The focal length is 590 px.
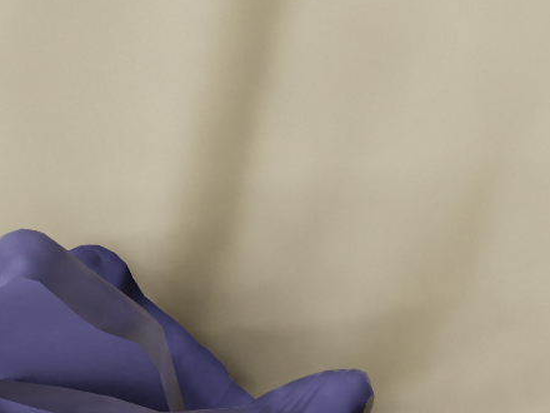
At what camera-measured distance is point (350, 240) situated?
0.173 m

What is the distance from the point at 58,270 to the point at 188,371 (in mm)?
78

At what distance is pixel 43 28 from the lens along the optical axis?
0.153 metres

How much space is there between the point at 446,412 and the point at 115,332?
13.2 centimetres

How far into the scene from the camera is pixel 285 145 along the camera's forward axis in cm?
16.3

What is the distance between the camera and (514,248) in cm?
17.5

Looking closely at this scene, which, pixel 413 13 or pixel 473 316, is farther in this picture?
pixel 473 316

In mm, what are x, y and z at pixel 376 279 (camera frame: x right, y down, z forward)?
(31, 22, 177)

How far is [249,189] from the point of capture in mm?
167

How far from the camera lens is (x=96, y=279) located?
0.112 m

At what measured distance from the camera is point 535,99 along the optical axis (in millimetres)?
160

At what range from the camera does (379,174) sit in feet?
0.546

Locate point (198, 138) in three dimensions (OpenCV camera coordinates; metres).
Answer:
(-0.020, -0.018, 0.162)

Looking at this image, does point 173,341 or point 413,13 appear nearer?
point 413,13

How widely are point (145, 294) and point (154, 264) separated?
10mm

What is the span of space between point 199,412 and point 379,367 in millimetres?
99

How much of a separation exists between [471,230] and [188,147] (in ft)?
0.284

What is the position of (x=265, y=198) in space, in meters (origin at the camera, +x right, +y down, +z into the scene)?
(-0.002, -0.002, 0.168)

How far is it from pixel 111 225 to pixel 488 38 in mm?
116

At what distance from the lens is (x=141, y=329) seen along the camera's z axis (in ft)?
0.364
